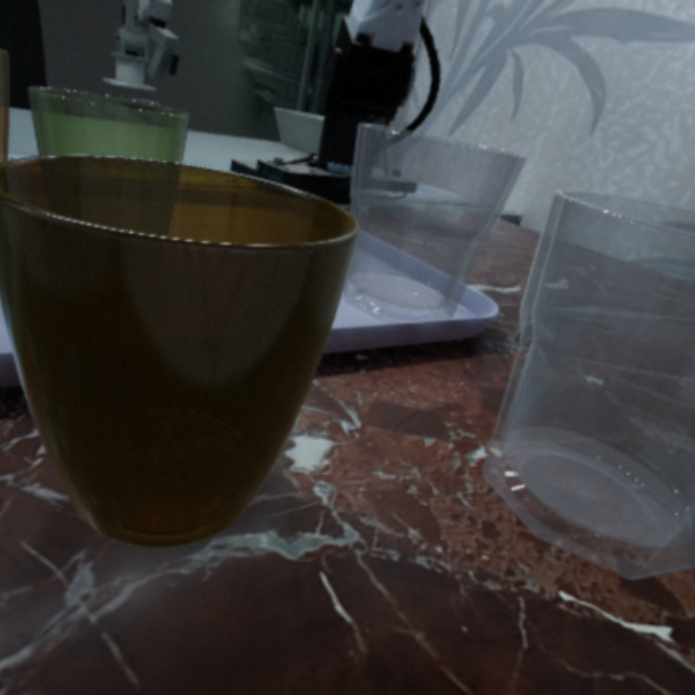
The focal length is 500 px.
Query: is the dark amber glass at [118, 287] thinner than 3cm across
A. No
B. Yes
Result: A
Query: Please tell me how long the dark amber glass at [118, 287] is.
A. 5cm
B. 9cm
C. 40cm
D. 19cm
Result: B
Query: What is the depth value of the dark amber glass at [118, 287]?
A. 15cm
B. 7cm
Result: B
